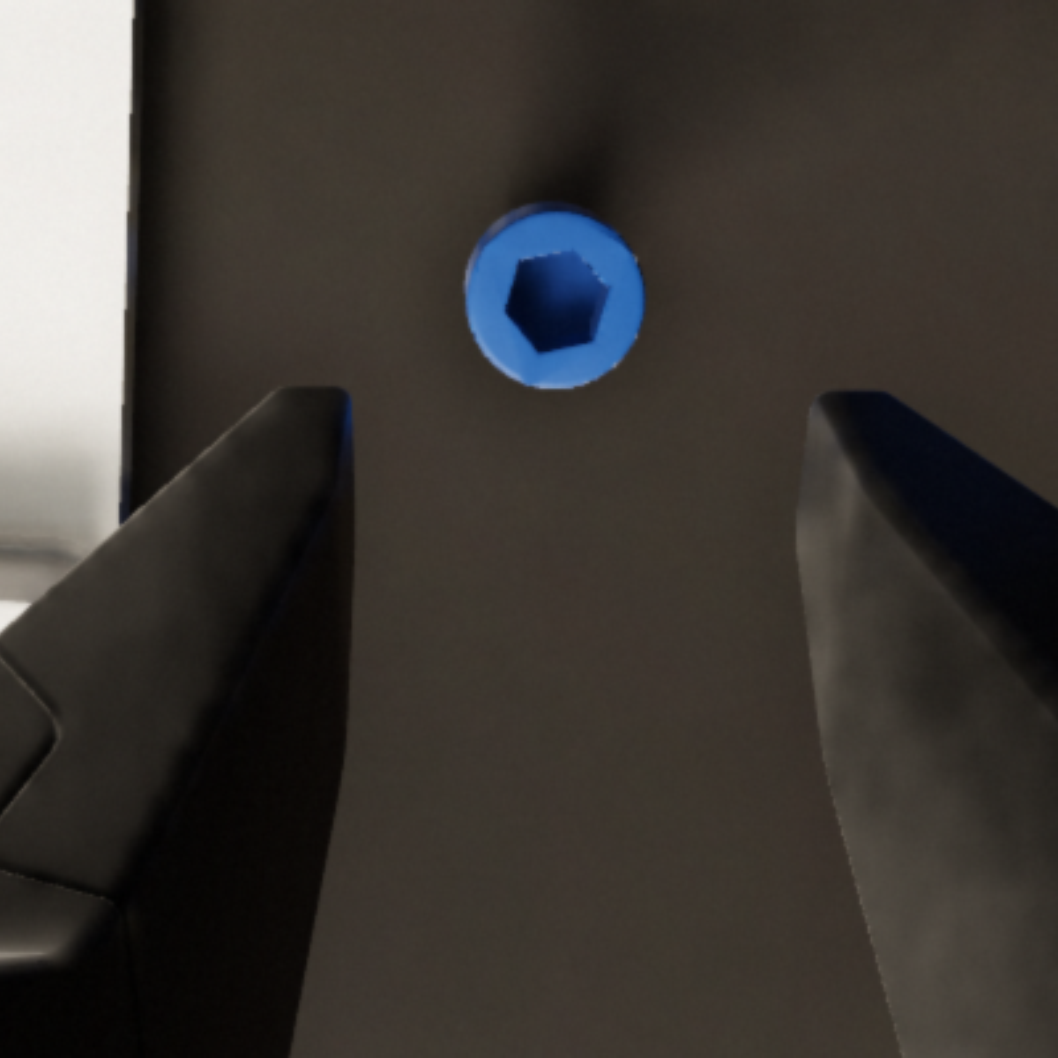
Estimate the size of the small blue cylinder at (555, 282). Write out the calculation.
Physical size: about 1.3 cm
Edge pixels: (555, 201), (555, 388)
Size in the image = 388 - 201 = 187 px
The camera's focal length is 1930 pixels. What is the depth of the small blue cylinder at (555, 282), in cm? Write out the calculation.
Depth = focal length * physical size / size in the image = 1930 * 1.3 / 187 = 13.4 cm
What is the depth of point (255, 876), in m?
0.08
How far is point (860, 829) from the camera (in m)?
0.10
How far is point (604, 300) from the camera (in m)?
0.14
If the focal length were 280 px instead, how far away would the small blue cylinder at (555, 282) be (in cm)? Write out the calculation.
Depth = focal length * physical size / size in the image = 280 * 1.3 / 187 = 1.9 cm
